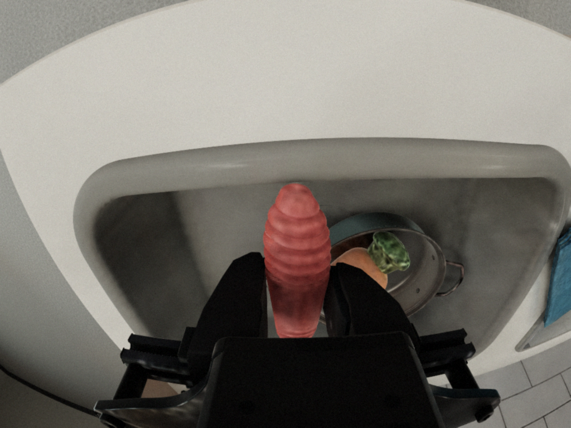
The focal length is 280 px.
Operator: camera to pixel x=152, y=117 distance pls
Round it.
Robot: about 8 cm
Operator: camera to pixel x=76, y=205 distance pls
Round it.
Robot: about 9 cm
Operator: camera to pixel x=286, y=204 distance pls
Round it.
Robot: about 8 cm
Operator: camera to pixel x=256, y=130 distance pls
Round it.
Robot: about 8 cm
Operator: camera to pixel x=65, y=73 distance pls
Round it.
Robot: about 7 cm
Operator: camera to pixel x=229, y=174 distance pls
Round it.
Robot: about 9 cm
